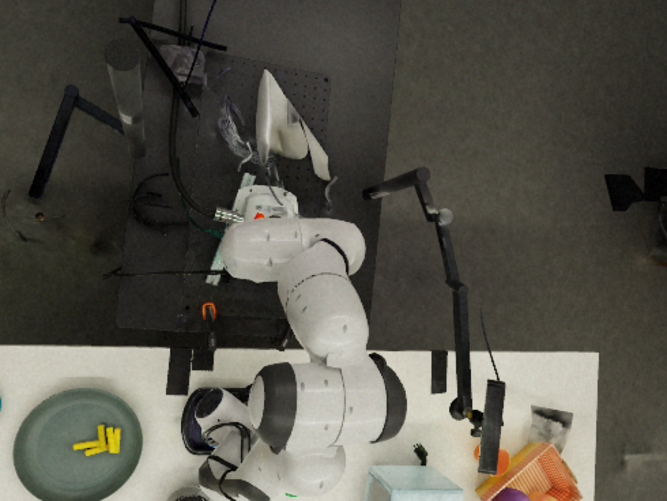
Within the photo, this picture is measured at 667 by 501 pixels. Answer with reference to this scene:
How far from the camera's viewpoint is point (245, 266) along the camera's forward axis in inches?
38.64

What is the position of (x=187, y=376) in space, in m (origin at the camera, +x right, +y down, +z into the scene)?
(-0.338, 0.292, 1.378)

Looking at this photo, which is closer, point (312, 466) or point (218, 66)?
point (312, 466)

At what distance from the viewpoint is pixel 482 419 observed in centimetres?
112.2

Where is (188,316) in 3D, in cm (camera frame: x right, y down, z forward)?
(-33.4, 15.3, 137.3)

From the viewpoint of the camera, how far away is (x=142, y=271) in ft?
4.416

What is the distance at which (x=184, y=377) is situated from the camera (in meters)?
1.377

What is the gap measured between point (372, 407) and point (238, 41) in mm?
996

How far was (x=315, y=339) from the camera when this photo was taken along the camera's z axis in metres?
0.784

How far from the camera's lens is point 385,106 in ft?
5.003

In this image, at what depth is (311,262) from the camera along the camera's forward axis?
0.889 m

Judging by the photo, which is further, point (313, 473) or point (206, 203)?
point (206, 203)

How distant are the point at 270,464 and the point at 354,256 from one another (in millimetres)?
367

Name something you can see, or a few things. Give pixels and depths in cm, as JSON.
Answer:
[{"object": "grey plate", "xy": [63, 411], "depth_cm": 129.8}, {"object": "white pointed shell", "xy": [272, 124], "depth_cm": 141.5}]

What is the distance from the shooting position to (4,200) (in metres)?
1.939

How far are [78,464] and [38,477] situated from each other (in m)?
0.077

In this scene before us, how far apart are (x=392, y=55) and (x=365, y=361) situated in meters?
0.990

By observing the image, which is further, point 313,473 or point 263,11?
point 263,11
